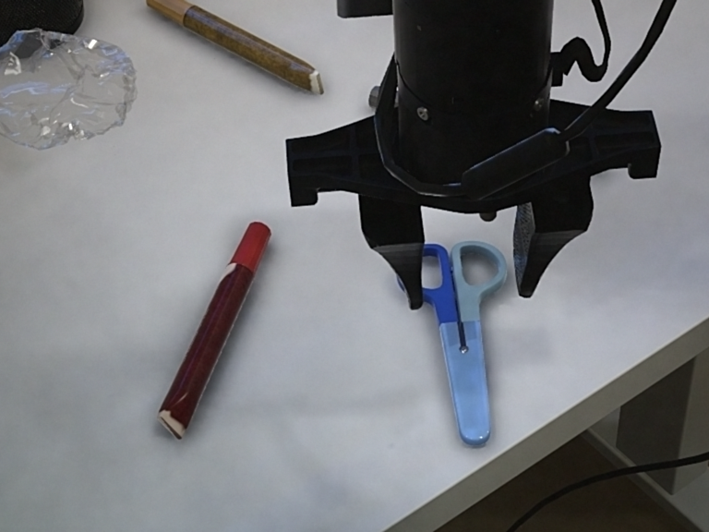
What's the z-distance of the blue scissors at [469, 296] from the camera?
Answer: about 0.771 m
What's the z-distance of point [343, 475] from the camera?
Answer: about 0.709 m
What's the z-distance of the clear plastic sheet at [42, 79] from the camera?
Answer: about 0.880 m
